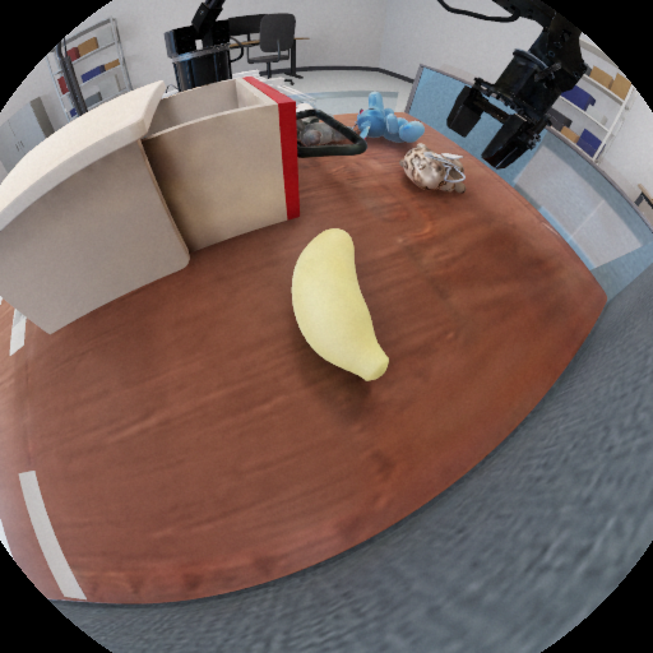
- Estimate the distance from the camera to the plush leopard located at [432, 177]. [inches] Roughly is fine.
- around 7 inches
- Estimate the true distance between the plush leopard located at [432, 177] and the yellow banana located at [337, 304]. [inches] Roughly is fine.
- around 6 inches
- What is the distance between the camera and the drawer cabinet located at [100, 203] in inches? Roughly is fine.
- around 4 inches
